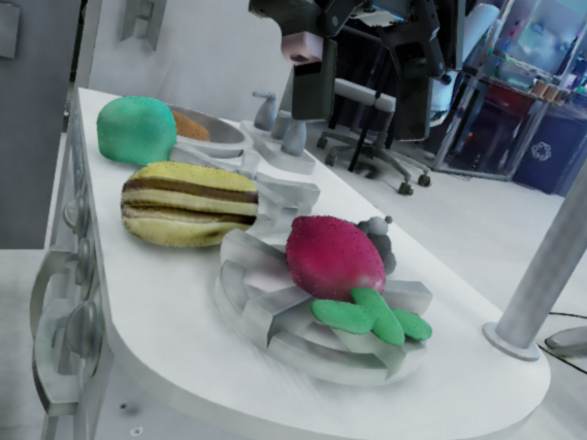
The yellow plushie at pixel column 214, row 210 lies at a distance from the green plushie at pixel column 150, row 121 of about 14.9 centimeters.
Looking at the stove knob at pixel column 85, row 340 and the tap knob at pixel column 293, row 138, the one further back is the tap knob.
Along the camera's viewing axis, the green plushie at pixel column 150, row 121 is 42.9 centimeters out.
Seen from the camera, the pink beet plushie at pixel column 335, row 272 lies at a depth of 26.9 centimeters.
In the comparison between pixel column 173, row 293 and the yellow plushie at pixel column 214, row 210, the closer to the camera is pixel column 173, row 293.
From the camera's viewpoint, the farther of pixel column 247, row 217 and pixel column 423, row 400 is pixel column 247, row 217.
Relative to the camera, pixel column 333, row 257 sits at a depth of 27.0 centimeters.
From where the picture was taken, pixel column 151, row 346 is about 23.5 centimeters away.
